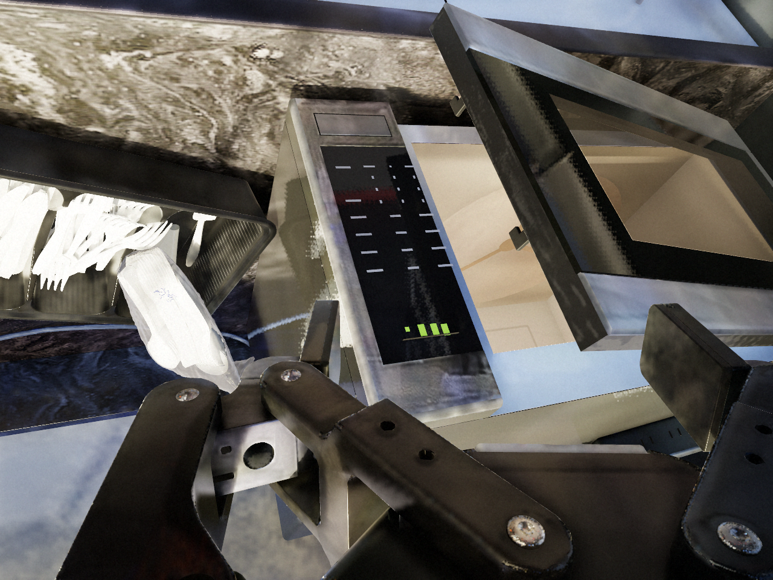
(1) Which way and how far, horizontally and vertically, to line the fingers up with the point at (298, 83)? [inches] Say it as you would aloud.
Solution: Four inches to the left, one inch up
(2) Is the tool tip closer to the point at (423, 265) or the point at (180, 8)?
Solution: The point at (423, 265)
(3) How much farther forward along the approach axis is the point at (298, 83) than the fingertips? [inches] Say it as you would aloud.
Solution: Seventeen inches
